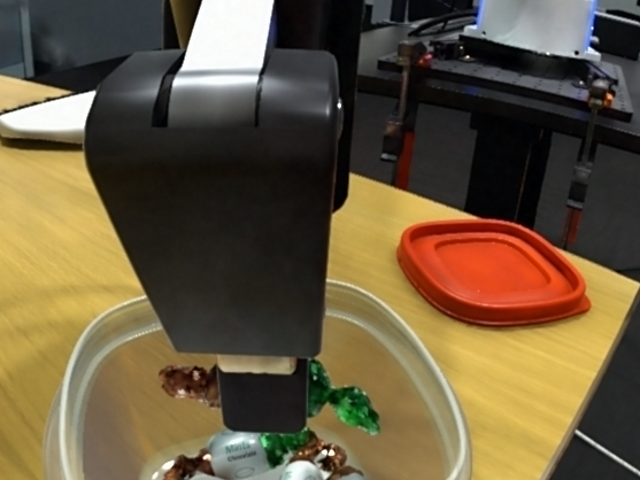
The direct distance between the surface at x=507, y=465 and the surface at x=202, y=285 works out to 197 mm.
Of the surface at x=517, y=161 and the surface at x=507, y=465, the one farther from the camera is the surface at x=517, y=161.
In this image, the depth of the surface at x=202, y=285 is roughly 79 mm.
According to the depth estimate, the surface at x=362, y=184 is 493 mm from the camera.
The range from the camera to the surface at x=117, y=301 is 322 mm.
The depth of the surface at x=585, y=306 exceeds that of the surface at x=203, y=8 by 267 mm.
